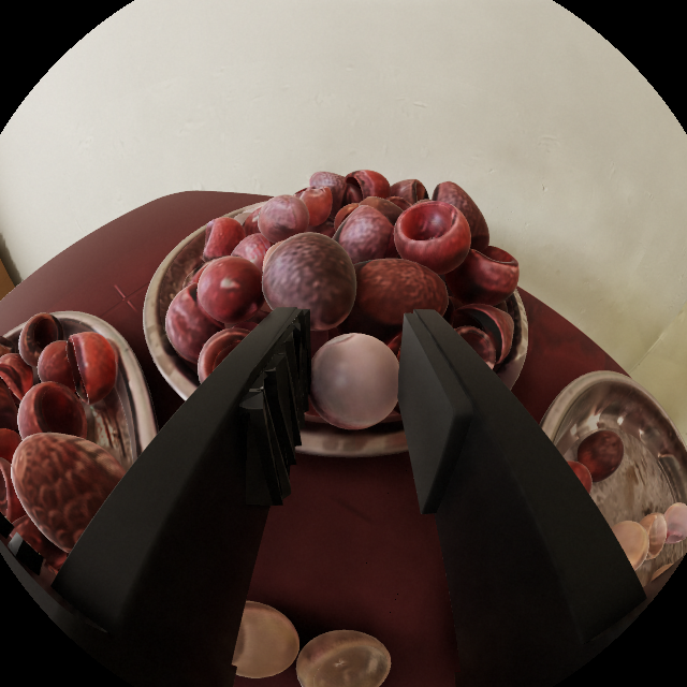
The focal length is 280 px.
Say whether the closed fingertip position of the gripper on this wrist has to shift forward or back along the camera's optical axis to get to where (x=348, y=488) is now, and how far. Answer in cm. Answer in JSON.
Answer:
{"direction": "forward", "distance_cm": 2.4}

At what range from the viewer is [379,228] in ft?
0.43

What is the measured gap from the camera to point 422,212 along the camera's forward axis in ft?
0.41

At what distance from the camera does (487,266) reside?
0.405 ft

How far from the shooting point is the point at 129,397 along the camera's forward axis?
97mm

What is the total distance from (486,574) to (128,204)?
1102 mm

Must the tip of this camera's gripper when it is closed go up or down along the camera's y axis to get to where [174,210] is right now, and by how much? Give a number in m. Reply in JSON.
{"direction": "up", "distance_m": 0.176}

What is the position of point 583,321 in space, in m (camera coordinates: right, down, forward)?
(0.944, -0.087, 0.801)

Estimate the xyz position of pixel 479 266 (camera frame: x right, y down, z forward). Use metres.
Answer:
(0.069, -0.039, 0.126)

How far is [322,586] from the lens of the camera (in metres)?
0.08

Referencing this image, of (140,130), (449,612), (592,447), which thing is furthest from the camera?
(140,130)

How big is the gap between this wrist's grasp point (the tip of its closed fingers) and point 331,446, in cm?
3.6

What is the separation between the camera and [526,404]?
0.470ft

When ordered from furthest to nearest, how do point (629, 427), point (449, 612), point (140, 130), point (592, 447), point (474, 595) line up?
point (140, 130) → point (629, 427) → point (592, 447) → point (449, 612) → point (474, 595)

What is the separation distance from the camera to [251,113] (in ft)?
1.58

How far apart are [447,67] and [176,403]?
748 millimetres

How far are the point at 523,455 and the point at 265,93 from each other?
2.493 feet

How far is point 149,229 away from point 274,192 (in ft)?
1.57

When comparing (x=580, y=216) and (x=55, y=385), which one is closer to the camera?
(x=55, y=385)

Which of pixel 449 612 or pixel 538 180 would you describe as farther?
pixel 538 180

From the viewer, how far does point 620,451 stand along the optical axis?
9.2 cm

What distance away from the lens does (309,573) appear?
8.0cm

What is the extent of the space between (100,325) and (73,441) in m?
0.09

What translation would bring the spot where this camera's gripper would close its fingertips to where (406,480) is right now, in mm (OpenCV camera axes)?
(25, 58, 28)

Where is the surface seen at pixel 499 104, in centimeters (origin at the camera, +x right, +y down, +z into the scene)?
(36.1, -55.1, 39.6)

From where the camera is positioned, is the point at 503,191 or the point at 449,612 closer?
the point at 449,612

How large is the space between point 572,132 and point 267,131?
779 mm
